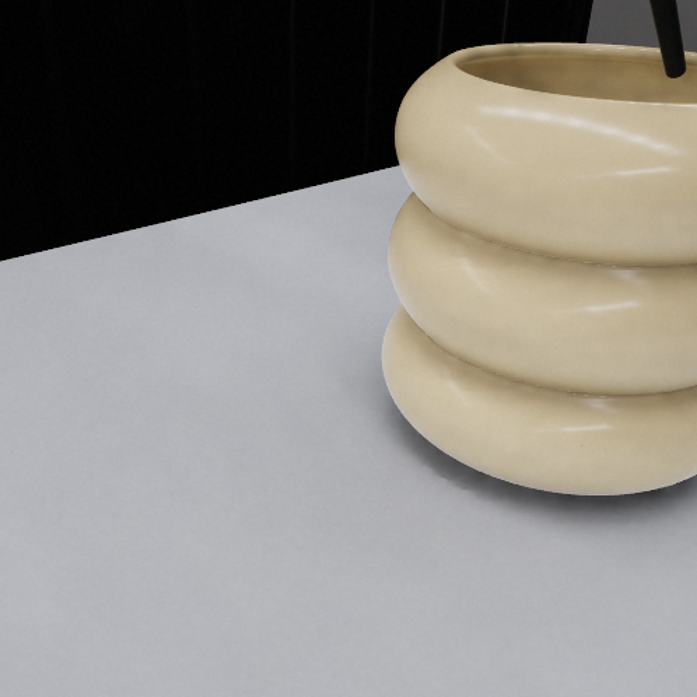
From the lens, the cream ribbed jar at [567, 314] is about 18.6 cm away.
The real-world distance between the cream ribbed jar at [567, 314] and point [198, 53] is approximately 130.4 cm.
The photo places point [86, 340] at a depth of 28.5 cm.
The distance from the camera to point [112, 412] is 24.7 cm.
